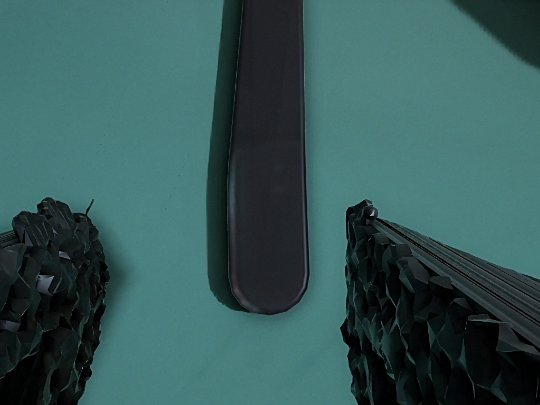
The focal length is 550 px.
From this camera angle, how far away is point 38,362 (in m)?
0.065

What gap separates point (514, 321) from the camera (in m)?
0.033

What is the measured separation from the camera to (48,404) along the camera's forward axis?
6.6 cm

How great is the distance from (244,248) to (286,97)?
3.8 cm

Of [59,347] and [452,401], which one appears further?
[59,347]

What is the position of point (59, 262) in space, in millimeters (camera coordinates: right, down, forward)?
(-25, 7, 66)

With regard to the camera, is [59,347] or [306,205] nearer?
[59,347]

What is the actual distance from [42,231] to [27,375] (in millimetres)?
16

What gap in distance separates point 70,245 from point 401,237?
0.135 feet

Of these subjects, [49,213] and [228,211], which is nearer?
[49,213]

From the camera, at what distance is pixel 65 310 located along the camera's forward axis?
0.071 meters

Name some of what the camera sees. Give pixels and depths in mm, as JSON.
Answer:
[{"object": "black bar", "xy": [269, 246], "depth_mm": 127}]

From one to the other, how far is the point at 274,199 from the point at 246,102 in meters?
0.025

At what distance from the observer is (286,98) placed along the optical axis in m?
0.133

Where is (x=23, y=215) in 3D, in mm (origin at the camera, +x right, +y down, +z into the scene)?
(-27, 1, 60)

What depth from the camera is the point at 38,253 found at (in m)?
0.062

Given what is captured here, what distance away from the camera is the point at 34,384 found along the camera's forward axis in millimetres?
63

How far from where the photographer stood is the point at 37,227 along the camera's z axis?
0.204 ft
